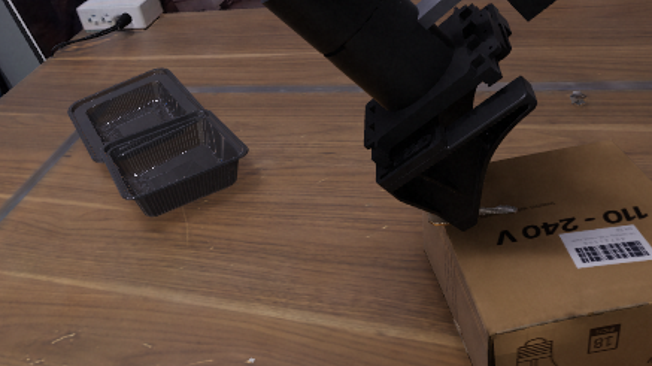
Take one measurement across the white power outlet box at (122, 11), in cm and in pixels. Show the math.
Physical size: about 15.7 cm
Edges: (77, 14), (162, 9)
Apparent size = sqrt((162 - 77)^2 + (14 - 9)^2) = 85 px
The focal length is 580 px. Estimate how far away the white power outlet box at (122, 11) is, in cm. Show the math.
Distance from the camera = focal length * physical size / apparent size = 580 * 15.7 / 85 = 107.1 cm
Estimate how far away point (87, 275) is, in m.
0.571
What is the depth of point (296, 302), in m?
0.494
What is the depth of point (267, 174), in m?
0.643
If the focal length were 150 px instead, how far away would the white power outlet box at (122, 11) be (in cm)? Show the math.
Distance from the camera = focal length * physical size / apparent size = 150 * 15.7 / 85 = 27.7 cm
